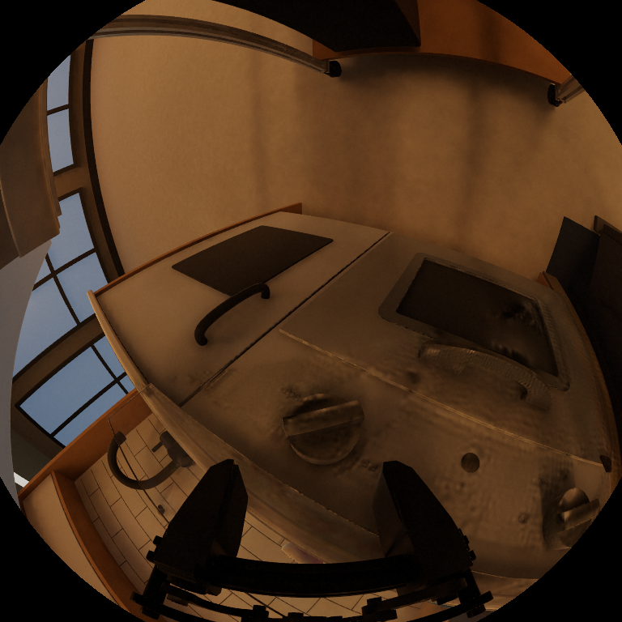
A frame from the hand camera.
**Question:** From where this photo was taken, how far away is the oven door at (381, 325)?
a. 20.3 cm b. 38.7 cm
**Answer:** a

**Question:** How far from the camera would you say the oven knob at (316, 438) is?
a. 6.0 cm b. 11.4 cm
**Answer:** b

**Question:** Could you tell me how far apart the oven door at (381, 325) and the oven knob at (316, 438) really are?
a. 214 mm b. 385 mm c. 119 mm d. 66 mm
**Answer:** c

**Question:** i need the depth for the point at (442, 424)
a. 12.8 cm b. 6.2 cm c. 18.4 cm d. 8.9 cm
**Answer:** a

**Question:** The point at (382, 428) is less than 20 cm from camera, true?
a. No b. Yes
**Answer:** b

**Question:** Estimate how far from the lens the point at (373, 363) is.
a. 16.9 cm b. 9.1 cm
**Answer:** a

